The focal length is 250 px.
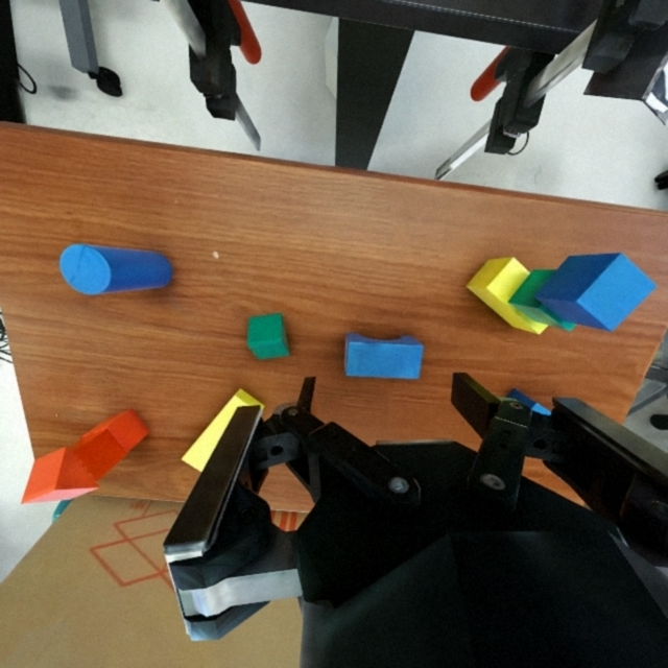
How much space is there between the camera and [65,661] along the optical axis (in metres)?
0.189

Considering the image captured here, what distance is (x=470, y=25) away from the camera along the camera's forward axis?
0.161 meters

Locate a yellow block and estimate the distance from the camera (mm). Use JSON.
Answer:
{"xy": [490, 285], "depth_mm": 185}

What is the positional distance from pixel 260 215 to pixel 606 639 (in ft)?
0.762

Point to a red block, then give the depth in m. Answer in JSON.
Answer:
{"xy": [58, 469], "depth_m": 0.174}

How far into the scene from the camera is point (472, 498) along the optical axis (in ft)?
0.226

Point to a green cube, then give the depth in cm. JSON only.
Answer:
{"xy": [547, 316], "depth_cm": 16.4}

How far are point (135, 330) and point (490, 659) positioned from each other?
27.9 cm

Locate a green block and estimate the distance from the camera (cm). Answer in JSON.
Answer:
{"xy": [266, 328], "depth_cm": 21.1}

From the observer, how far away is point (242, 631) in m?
0.213

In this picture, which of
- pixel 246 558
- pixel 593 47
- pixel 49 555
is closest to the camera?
pixel 246 558

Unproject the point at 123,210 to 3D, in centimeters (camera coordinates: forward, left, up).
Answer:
(19.8, 16.7, 9.8)

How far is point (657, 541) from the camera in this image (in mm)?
62

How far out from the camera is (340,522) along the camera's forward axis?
6.5 cm

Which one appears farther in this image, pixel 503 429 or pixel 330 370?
pixel 330 370

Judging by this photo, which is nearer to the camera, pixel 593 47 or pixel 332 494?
pixel 332 494

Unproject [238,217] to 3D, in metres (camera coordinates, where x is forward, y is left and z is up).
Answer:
(0.200, 0.077, 0.093)

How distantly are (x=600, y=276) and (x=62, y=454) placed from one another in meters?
0.355

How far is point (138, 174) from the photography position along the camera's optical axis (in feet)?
0.628

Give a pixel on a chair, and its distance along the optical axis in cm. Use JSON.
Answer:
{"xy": [78, 16], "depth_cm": 66.1}

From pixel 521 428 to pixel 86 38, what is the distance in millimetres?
1272

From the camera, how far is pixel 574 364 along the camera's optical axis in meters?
0.234

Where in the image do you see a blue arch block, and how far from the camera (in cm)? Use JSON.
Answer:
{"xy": [408, 359], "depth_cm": 20.0}
